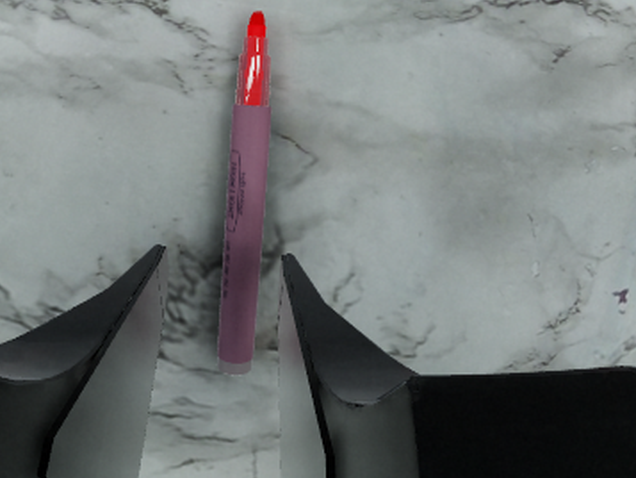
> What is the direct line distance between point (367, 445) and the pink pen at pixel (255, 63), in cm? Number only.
12.3
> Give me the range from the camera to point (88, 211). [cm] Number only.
16.7
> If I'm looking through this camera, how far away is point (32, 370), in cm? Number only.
6.1
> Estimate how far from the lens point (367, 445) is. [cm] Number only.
4.5
